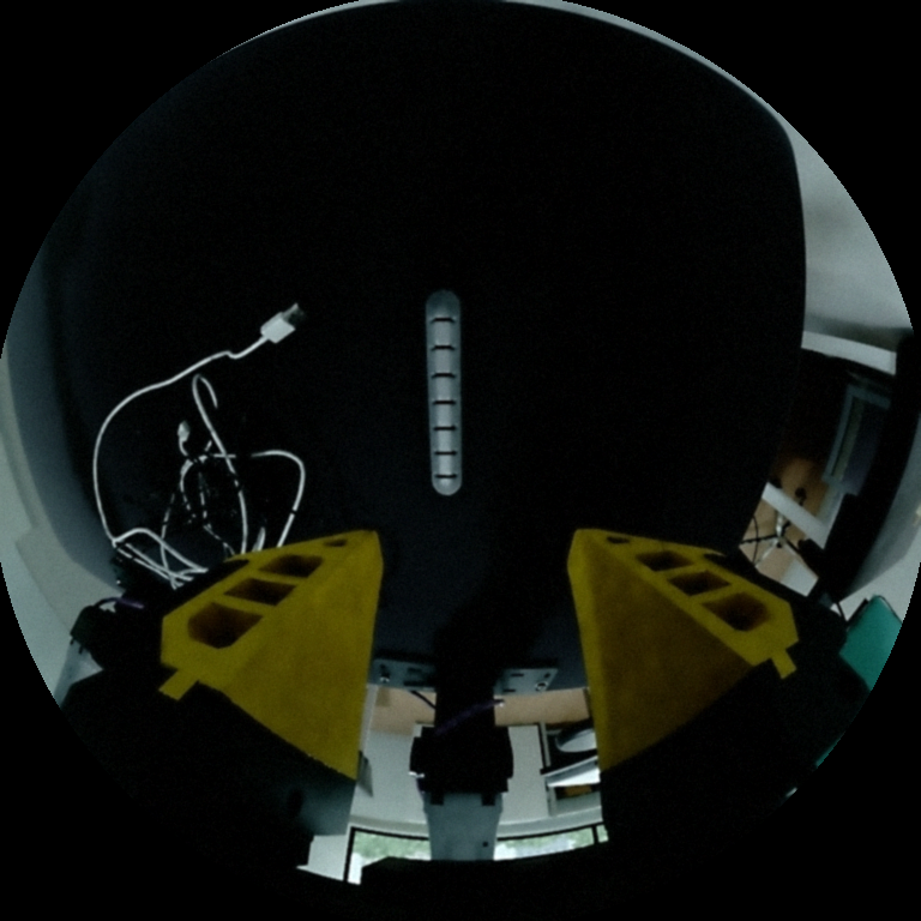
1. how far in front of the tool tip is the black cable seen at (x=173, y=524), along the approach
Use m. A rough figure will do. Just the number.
0.08
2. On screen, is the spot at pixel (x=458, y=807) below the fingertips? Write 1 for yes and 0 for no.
1
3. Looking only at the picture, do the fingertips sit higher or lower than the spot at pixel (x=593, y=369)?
lower
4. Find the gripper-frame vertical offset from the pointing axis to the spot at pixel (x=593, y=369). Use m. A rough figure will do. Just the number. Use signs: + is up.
+0.03
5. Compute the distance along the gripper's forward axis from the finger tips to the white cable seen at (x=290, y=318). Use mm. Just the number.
117
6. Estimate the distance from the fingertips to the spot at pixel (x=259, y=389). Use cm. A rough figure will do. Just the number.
19
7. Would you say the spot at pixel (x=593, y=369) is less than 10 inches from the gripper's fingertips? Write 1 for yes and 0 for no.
1
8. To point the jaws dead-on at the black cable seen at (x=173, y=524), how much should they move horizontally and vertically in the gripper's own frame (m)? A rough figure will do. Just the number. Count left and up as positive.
[+0.24, -0.07]
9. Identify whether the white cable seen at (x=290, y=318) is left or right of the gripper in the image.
left
